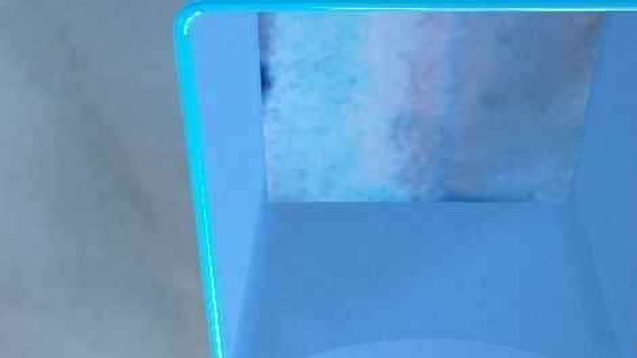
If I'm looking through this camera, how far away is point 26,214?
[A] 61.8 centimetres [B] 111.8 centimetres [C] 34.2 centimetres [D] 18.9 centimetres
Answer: D
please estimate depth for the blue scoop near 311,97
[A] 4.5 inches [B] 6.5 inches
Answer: B
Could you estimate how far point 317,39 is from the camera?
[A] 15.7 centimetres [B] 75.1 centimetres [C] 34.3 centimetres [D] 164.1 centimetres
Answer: A
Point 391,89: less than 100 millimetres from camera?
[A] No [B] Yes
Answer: A
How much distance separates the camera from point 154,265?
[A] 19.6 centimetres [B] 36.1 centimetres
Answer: A
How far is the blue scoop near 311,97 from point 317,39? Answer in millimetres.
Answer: 10 millimetres
